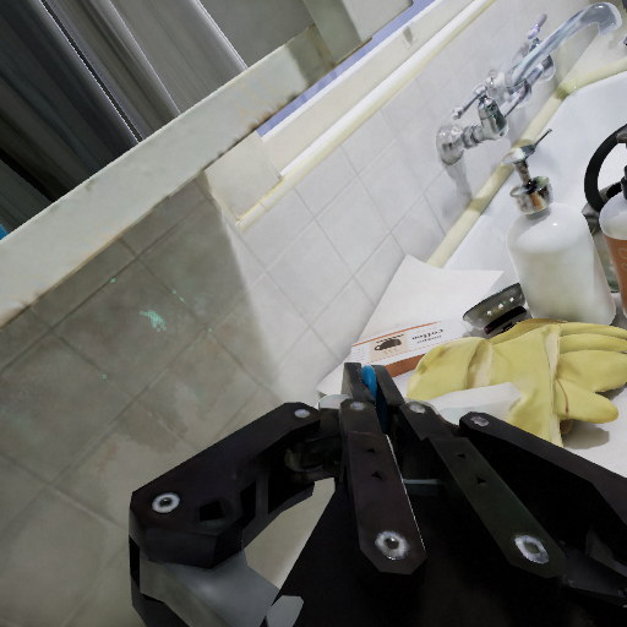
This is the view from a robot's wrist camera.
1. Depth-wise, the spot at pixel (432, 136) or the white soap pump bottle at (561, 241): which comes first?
The white soap pump bottle at (561, 241).
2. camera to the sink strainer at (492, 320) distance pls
43.2 cm.
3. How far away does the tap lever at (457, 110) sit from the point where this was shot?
58.7 cm.
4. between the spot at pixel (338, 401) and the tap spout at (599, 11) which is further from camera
The tap spout at (599, 11).
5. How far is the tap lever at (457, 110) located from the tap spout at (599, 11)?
21.4 cm.
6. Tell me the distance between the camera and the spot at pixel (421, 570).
6.5 cm.
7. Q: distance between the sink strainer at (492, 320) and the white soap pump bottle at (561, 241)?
11.7 cm.
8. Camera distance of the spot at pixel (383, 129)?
61.8 cm.
